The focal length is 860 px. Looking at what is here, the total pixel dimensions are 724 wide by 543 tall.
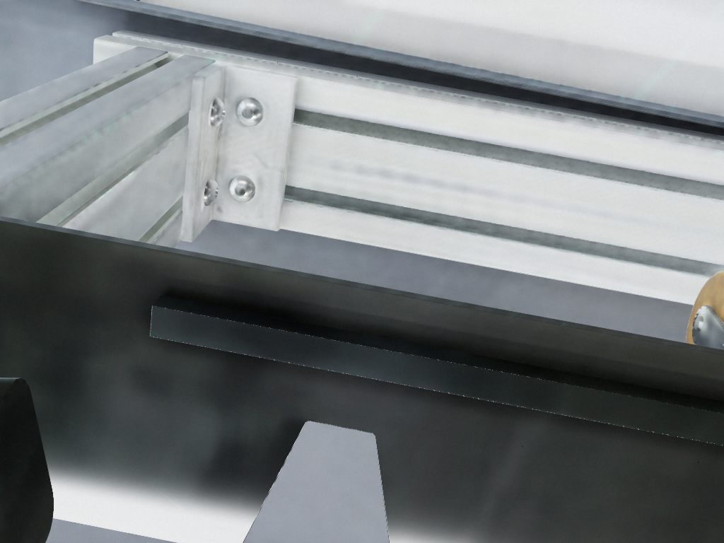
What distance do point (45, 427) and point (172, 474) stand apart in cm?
3.3

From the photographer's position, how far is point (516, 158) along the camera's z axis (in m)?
0.419

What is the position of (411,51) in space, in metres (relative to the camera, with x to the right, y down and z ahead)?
(0.025, -0.112, 0.435)

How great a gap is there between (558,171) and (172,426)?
0.259 meters

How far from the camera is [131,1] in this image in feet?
1.362

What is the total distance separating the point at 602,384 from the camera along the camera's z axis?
0.619ft

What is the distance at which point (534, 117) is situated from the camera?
1.311ft

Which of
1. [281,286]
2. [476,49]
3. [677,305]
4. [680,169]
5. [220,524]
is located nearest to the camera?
[281,286]

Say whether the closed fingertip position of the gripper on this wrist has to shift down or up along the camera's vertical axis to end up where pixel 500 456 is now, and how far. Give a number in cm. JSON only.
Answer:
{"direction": "down", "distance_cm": 2.9}

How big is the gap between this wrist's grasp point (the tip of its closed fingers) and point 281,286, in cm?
8.2

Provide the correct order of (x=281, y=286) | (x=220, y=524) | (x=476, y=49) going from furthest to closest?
(x=476, y=49) > (x=220, y=524) > (x=281, y=286)

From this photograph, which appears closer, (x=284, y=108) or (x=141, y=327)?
(x=141, y=327)

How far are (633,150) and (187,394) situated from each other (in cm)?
27.2

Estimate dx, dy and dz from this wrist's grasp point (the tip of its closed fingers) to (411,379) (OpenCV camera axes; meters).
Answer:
(0.006, 0.009, 0.077)

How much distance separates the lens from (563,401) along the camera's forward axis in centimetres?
18.8

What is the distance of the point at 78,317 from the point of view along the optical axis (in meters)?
0.200

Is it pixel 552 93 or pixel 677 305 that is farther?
pixel 677 305

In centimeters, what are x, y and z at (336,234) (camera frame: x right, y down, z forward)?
(-1.3, -1.9, 43.1)

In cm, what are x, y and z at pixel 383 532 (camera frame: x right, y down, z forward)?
(1.4, 16.6, 54.5)

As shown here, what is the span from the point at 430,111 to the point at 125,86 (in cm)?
14.4

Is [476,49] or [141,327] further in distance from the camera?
[476,49]

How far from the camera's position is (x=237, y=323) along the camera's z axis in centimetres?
18.9

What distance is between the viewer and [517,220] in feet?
1.372

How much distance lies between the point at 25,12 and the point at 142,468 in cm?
32.0

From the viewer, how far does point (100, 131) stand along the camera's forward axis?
272 millimetres

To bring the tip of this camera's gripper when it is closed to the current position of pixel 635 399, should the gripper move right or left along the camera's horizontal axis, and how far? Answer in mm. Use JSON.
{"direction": "right", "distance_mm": 54}

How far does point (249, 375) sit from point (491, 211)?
0.791 feet
